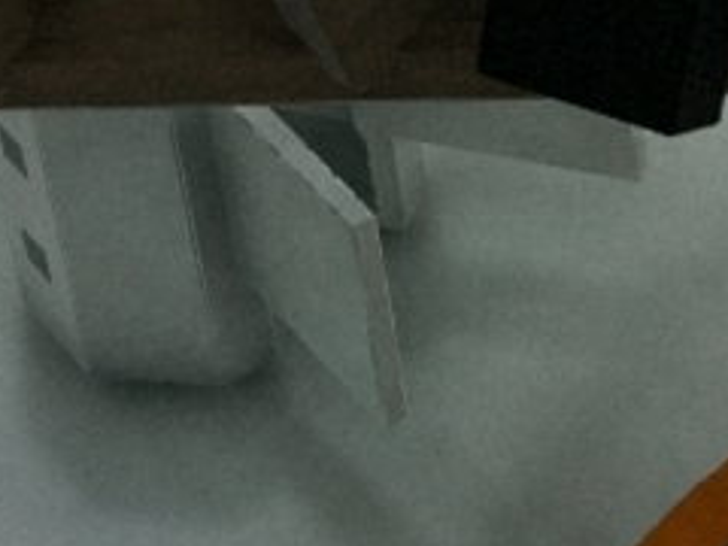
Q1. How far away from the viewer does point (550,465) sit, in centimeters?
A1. 57.2 cm.

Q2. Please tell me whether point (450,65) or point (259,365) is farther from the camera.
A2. Point (259,365).

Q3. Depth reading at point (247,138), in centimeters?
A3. 55.2 cm.

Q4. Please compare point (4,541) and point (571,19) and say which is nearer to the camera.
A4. Point (571,19).

